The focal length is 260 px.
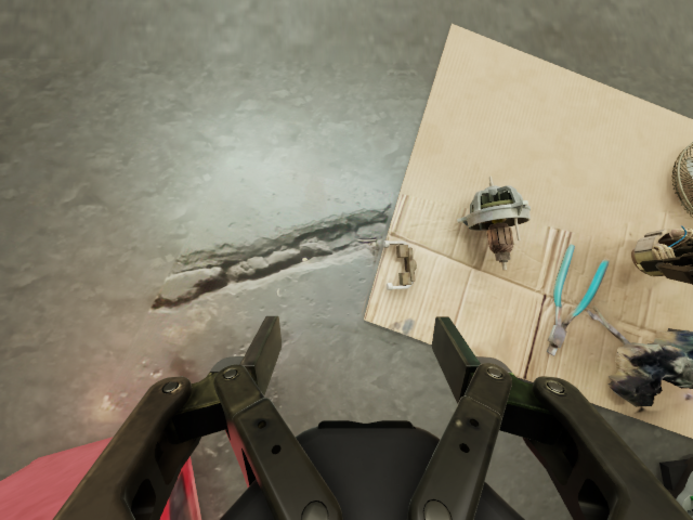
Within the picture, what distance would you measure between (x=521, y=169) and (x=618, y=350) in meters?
0.432

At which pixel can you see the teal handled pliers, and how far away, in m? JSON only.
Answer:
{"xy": [553, 346], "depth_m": 0.529}

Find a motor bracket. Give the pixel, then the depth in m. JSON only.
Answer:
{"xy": [404, 277], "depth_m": 0.508}

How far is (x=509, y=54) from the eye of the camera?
61.6cm

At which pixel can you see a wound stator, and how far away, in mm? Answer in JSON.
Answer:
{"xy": [664, 242], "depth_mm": 527}

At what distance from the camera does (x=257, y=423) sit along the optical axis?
0.244 ft

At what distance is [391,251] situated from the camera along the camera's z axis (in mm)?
536

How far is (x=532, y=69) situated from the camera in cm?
61.5

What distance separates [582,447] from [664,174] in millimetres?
902

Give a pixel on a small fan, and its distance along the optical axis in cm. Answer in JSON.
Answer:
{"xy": [679, 157], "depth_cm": 58.4}

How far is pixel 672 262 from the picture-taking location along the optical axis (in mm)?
469

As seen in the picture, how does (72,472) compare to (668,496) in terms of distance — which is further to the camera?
(72,472)

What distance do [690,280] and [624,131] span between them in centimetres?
40.0

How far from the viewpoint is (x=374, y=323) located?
515mm

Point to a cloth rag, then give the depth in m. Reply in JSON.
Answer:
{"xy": [640, 384], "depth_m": 0.501}

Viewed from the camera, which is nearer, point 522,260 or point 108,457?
point 108,457

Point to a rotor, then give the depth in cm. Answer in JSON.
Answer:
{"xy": [493, 204], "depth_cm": 47.1}

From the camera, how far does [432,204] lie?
1.822ft

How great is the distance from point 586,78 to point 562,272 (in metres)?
0.487

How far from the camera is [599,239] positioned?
1.887 ft

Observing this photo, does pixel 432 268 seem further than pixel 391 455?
Yes

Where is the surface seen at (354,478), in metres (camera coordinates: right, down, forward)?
(0.002, 0.057, 0.067)

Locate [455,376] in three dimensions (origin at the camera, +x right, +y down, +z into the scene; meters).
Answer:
(0.048, 0.052, 0.114)
